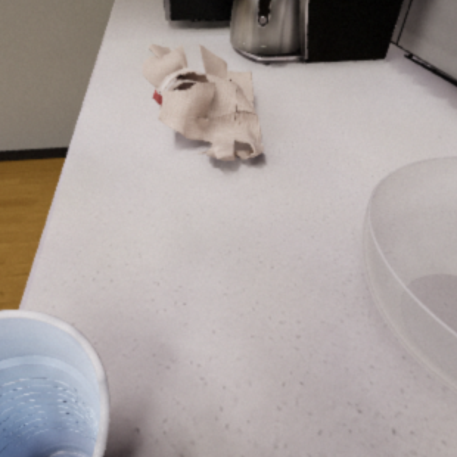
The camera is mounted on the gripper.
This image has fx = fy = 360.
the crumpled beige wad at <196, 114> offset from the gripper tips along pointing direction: 14.4 in
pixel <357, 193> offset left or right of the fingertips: Right by 7.1 in
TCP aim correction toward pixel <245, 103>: Right by 2.7 in, up by 7.1 in
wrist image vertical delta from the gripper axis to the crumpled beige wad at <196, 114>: Up by 6.5 in
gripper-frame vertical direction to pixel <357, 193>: Up
